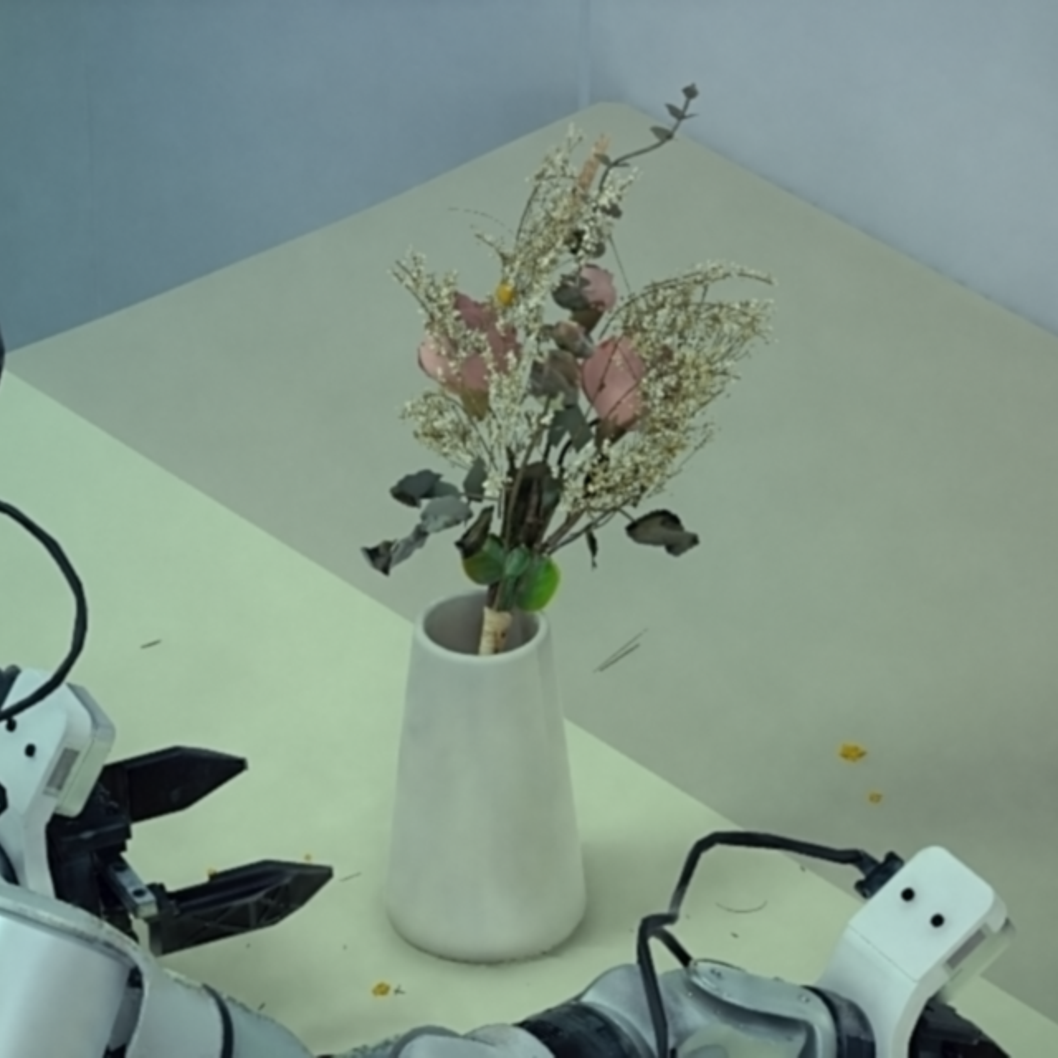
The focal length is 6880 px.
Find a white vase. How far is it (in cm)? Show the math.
Pixel: (493, 723)
Edge pixels: (397, 769), (571, 786)
Size in the image = √((571 − 397)² + (786 − 769)²) = 175 px
Physical size ≈ 7.1 cm
Depth = focal length × physical size ÷ size in the image = 6880 × 7.1 ÷ 175 = 279.1 cm
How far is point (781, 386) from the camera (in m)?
3.189
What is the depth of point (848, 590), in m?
3.037
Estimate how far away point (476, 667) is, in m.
2.733
